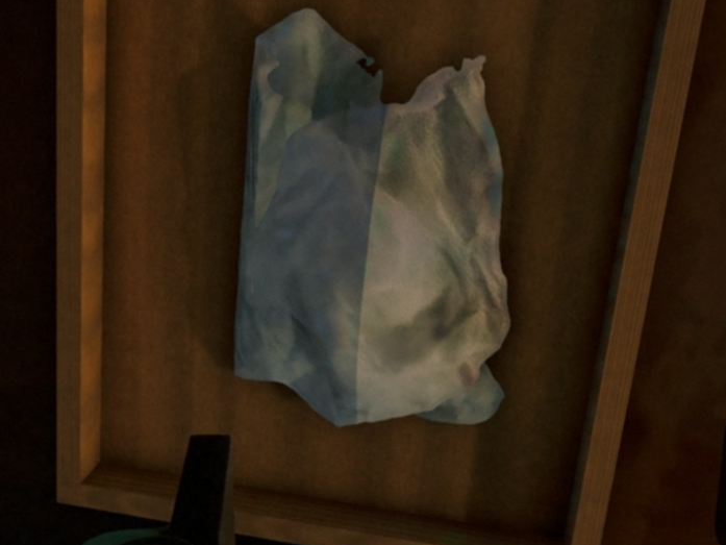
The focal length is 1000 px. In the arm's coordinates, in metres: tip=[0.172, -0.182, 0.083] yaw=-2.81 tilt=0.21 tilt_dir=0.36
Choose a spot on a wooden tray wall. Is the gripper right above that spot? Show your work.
Wooden tray wall: pixel (83, 148)
Where the gripper would land: (479, 277)
Offset right in the image ≈ -0.114 m
Offset up in the image ≈ 0.036 m
Image right, in the arm's axes = (cos(yaw), sin(yaw)) = (cos(-2.81), sin(-2.81)) = (-0.946, -0.326)
Image up, in the arm's axes = (-sin(yaw), cos(yaw)) = (0.326, -0.946)
Move = offset right × image right + offset up × image up = -0.114 × (-0.946, -0.326) + 0.036 × (0.326, -0.946) = (0.120, 0.003) m
Target = tip + move = (0.172, -0.182) + (0.120, 0.003) = (0.292, -0.179) m
Length of the move = √(0.120² + 0.003²) = 0.120 m
Lined up (within 0.02 m)? 0.120 ≥ 0.02, so no
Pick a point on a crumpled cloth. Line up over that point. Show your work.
Crumpled cloth: pixel (416, 292)
Where the gripper would land: (479, 277)
Offset right in the image ≈ -0.017 m
Offset up in the image ≈ -0.004 m
Image right, in the arm's axes = (cos(yaw), sin(yaw)) = (cos(-2.81), sin(-2.81)) = (-0.946, -0.326)
Image up, in the arm's axes = (-sin(yaw), cos(yaw)) = (0.326, -0.946)
Move = offset right × image right + offset up × image up = -0.017 × (-0.946, -0.326) + (-0.004) × (0.326, -0.946) = (0.015, 0.009) m
Target = tip + move = (0.172, -0.182) + (0.015, 0.009) = (0.187, -0.173) m
Length of the move = √(0.015² + 0.009²) = 0.017 m
Lined up already (within 0.02 m)? 0.017 < 0.02, so yes
